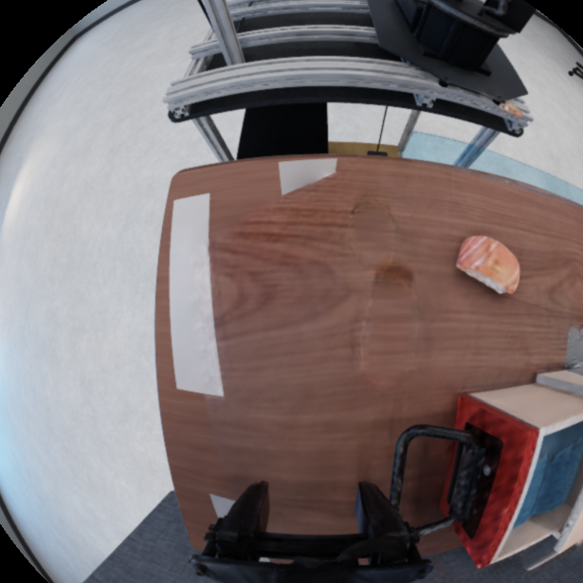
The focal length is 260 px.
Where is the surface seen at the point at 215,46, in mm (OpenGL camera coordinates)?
(-110, 328, -231)

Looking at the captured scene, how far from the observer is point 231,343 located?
7.30 inches

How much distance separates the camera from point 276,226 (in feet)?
0.630

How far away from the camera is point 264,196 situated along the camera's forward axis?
197 millimetres

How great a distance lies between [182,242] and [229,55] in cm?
25.6

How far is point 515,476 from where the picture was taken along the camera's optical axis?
75mm

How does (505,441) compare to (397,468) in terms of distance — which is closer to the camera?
(505,441)

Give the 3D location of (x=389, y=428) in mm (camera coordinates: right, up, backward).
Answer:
(71, -100, -163)

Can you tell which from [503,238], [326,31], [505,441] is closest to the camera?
[505,441]

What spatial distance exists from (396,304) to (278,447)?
139 millimetres

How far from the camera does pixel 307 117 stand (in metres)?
0.409

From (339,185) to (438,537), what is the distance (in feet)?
1.112

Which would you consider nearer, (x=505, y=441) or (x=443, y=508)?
(x=505, y=441)

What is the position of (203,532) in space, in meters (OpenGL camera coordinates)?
(-0.096, -0.232, -0.168)

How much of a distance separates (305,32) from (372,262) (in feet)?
1.029

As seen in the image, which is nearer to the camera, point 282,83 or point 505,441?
point 505,441

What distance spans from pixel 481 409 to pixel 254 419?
0.162 metres

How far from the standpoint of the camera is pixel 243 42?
0.763 ft

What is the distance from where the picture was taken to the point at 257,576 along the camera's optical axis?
5.6 cm

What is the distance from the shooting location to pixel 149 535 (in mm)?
177

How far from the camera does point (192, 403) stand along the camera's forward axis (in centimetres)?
18.4

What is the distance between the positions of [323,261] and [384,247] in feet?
0.150

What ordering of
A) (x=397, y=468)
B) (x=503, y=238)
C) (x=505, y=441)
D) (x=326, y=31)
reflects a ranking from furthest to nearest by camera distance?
(x=326, y=31)
(x=503, y=238)
(x=397, y=468)
(x=505, y=441)
